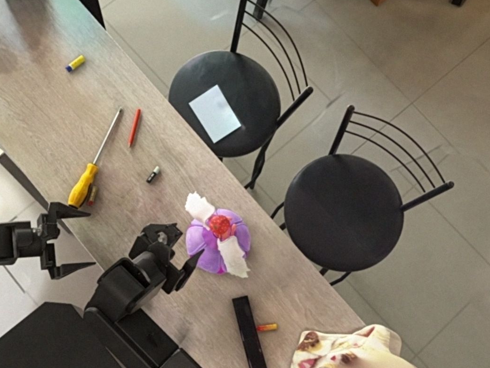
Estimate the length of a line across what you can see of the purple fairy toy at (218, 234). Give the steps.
Physical span ≈ 13.6 cm
Endpoints: (186, 235), (249, 234)
Span in the image = √((249 - 186)² + (235 - 234)²) = 63 px
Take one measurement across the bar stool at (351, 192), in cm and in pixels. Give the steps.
Physical span ≈ 32.2 cm
Endpoints: (316, 158), (399, 238)
Span in the image = √((399 - 316)² + (238 - 158)²) = 115 px
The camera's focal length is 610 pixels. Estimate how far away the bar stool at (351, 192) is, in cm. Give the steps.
Depth = focal length × physical span / span in the image = 610 × 32.2 / 115 = 170.8 cm
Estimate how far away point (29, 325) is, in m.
2.061
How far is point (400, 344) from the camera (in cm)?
132.6
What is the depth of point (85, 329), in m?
2.068
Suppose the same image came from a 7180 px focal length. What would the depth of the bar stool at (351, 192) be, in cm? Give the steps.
Depth = focal length × physical span / span in the image = 7180 × 32.2 / 115 = 2010.4 cm
